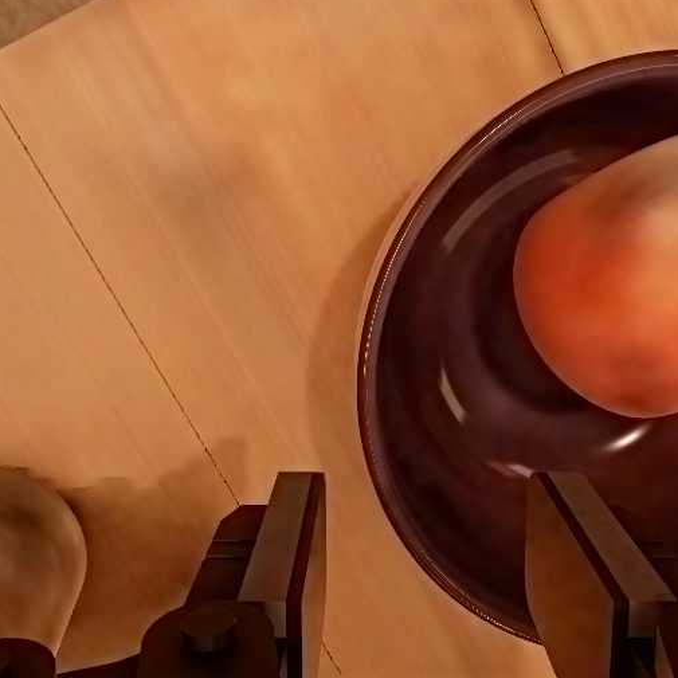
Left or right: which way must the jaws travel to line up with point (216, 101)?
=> left
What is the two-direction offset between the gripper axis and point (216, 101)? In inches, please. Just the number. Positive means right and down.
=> (-2.0, -2.9)
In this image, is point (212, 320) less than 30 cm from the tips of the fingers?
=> Yep.
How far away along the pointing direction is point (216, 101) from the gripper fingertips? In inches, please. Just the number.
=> 5.0
